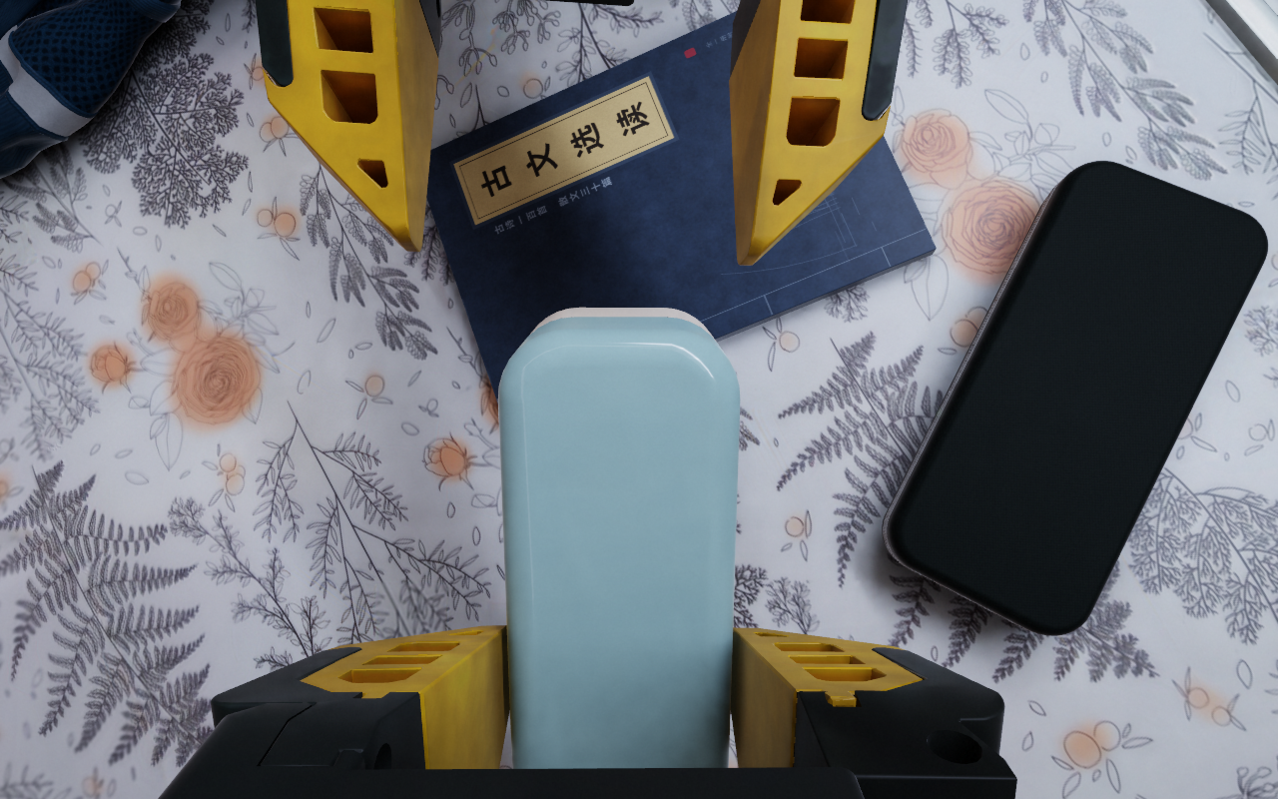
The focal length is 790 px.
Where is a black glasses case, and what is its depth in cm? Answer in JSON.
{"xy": [1121, 287], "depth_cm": 27.1}
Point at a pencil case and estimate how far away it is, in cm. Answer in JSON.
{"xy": [576, 472], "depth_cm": 13.6}
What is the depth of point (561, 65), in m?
0.352
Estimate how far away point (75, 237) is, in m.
0.384
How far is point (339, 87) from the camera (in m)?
0.159
